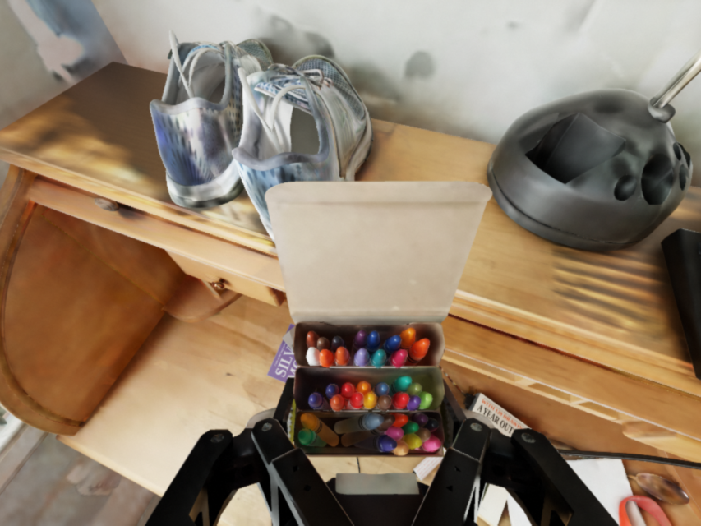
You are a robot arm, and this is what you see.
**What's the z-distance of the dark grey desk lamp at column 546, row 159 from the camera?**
30.3 cm

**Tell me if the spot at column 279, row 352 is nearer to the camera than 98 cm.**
yes

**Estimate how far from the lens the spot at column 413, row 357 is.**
15.4 cm

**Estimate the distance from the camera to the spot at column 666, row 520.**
49.7 cm

